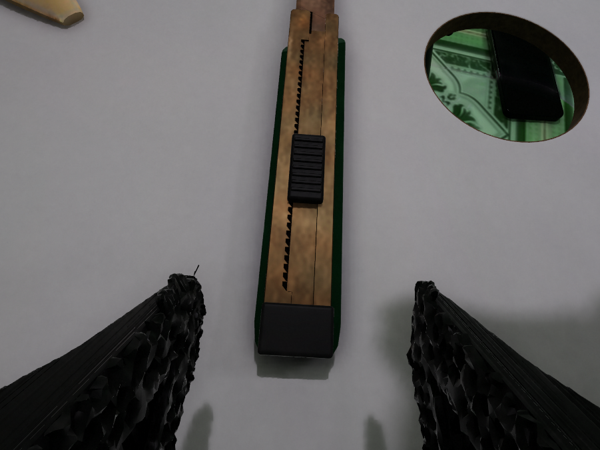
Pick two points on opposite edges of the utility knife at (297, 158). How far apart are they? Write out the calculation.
Physical size ≈ 2.8 cm
Opposite edges: (271, 157), (343, 161)
Apparent size = √((343 - 271)² + (161 - 157)²) = 72 px
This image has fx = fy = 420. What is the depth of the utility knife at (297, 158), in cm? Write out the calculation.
Distance = focal length · physical size / apparent size = 420 · 2.8 / 72 = 16.3 cm
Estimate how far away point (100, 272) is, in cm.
15.0
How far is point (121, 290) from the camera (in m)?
0.148
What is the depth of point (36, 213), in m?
0.158
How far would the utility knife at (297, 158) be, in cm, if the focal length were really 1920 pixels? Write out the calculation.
Distance = focal length · physical size / apparent size = 1920 · 2.8 / 72 = 74.7 cm
